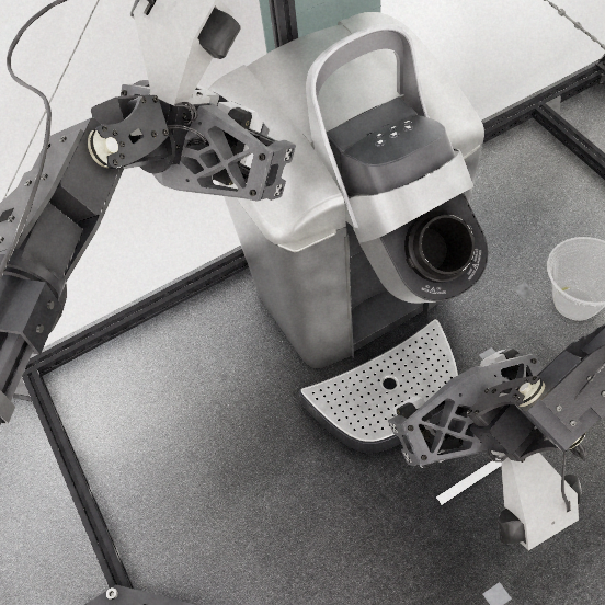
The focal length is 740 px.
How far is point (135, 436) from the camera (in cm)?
88.6
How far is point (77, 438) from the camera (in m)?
0.890
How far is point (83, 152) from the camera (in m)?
0.466
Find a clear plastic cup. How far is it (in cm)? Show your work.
Pixel: (596, 283)
Edge pixels: (569, 239), (603, 307)
Size in the image = √((603 − 569)² + (307 − 239)²) = 76 px
Real size ≈ 9.4 cm
Distance from the camera = focal length × real size ÷ size in the image = 740 × 9.4 ÷ 76 = 91.5 cm
